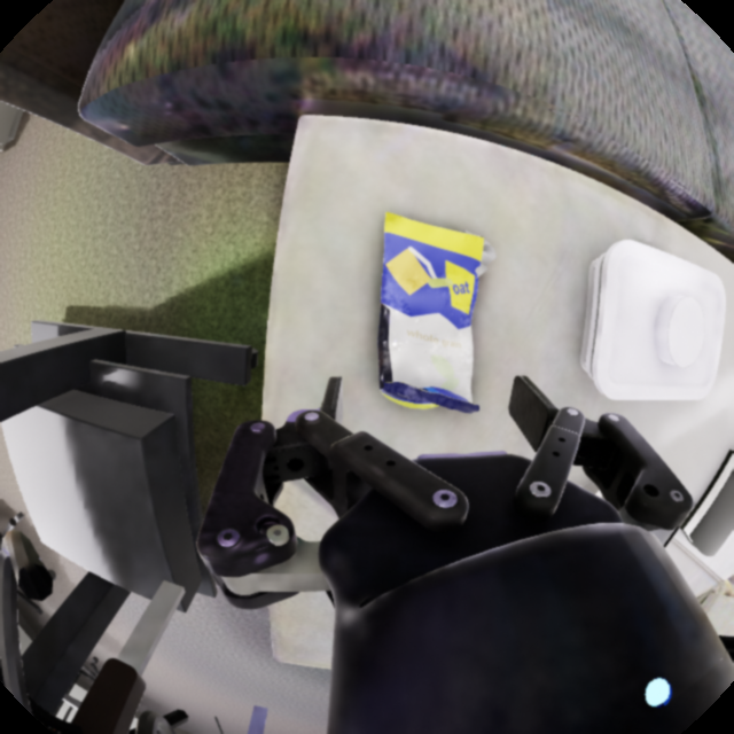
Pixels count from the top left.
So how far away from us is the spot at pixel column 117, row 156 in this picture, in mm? 547 millimetres
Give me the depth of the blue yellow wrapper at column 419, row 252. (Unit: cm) 18.4 centimetres
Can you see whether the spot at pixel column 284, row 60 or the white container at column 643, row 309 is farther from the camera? The spot at pixel column 284, row 60
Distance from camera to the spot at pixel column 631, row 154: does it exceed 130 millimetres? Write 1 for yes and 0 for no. 1
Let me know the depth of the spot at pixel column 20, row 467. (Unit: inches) 15.5 inches
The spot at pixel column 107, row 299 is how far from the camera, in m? 0.629 metres
